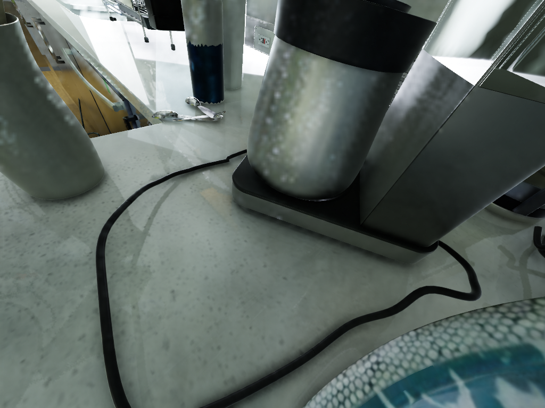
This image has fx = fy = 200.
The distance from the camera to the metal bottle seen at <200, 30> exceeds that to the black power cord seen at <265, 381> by 21.6 cm.
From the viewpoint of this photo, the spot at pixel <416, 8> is 52.0 cm away.
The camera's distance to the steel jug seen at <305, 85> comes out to 16.5 cm.
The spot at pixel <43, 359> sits 14.8 cm from the camera.
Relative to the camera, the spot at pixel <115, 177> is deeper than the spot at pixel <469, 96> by 14.8 cm.
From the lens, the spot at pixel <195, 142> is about 36.2 cm away.
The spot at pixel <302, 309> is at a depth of 19.9 cm.
